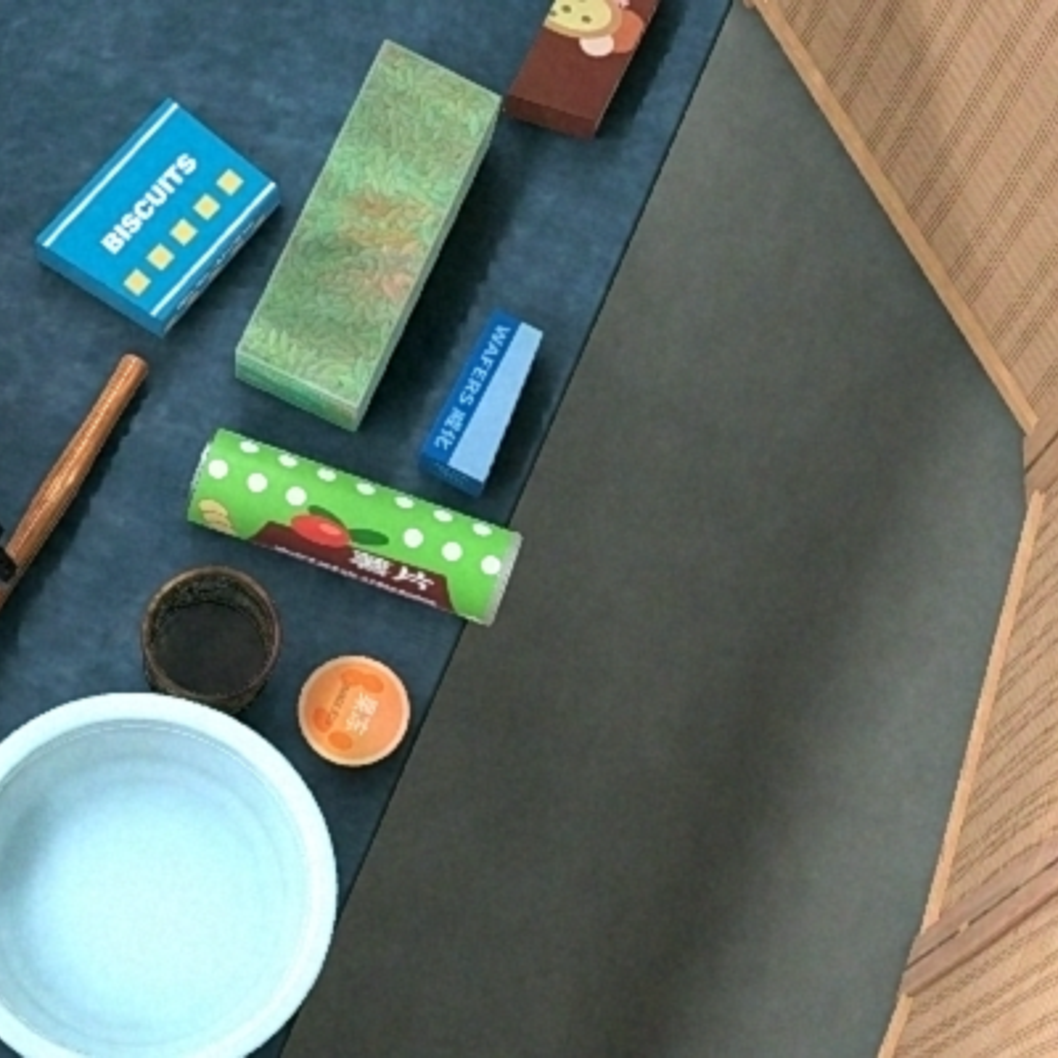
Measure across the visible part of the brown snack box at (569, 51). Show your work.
Actual span ≈ 6.7 cm
Endpoints: (537, 35), (621, 77)
Apparent span = √((621 - 537)² + (77 - 35)²) = 94 px
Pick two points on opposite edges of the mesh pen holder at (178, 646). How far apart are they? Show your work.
Actual span ≈ 9.5 cm
Endpoints: (143, 616), (277, 656)
Apparent span = √((277 - 143)² + (656 - 616)²) = 140 px
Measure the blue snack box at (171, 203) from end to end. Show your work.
Actual span ≈ 14.4 cm
Endpoints: (92, 295), (225, 143)
Apparent span = √((225 - 92)² + (295 - 143)²) = 202 px
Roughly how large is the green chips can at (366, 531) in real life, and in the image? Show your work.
Actual span ≈ 22.2 cm
Endpoints: (196, 471), (497, 578)
Apparent span = √((497 - 196)² + (578 - 471)²) = 319 px
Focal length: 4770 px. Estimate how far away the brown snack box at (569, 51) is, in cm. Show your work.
Distance = focal length × actual span / apparent span = 4770 × 6.7 / 94 = 340.0 cm
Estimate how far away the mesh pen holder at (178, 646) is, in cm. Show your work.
Distance = focal length × actual span / apparent span = 4770 × 9.5 / 140 = 323.7 cm
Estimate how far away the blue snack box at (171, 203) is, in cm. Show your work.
Distance = focal length × actual span / apparent span = 4770 × 14.4 / 202 = 340.0 cm
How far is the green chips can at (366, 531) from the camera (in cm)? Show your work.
Distance = focal length × actual span / apparent span = 4770 × 22.2 / 319 = 332.0 cm
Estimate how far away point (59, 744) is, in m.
3.250
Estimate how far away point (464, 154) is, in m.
3.351
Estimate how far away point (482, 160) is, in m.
3.451
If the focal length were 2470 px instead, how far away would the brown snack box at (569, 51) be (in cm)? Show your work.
Distance = focal length × actual span / apparent span = 2470 × 6.7 / 94 = 176.1 cm
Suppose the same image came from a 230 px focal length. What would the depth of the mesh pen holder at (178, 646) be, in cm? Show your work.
Distance = focal length × actual span / apparent span = 230 × 9.5 / 140 = 15.6 cm
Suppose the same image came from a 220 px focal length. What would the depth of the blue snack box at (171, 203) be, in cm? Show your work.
Distance = focal length × actual span / apparent span = 220 × 14.4 / 202 = 15.7 cm
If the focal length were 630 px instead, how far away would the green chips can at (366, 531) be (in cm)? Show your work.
Distance = focal length × actual span / apparent span = 630 × 22.2 / 319 = 43.8 cm
